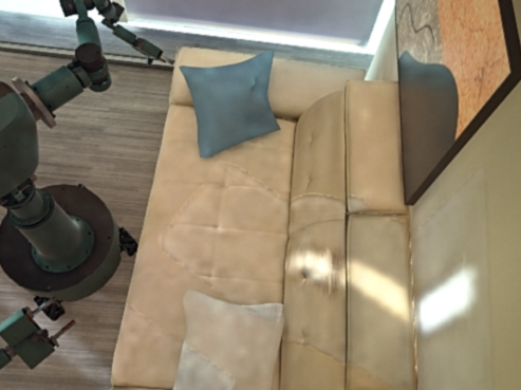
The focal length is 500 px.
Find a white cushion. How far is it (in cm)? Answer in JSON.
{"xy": [243, 355], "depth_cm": 175.8}
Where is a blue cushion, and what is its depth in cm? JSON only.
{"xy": [227, 115], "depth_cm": 220.3}
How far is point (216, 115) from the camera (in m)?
2.21
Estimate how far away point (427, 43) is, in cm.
176.7
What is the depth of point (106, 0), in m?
1.77
